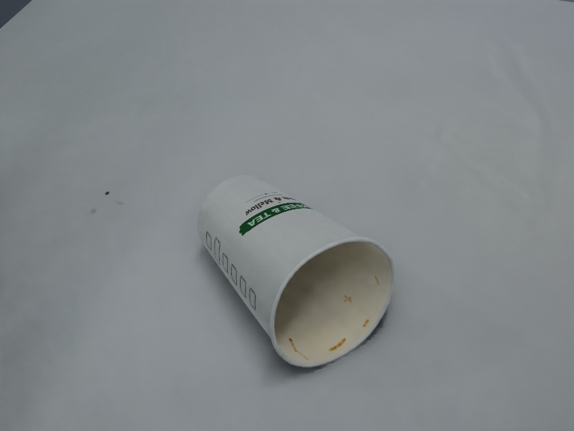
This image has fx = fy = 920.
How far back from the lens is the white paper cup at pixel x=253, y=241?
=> Close to 21.4 inches.
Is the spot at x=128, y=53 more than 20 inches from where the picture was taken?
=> Yes
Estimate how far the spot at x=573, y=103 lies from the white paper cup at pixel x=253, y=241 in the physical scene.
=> It comes to 12.9 inches.
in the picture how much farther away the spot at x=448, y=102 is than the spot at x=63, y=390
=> My estimate is 7.5 inches.
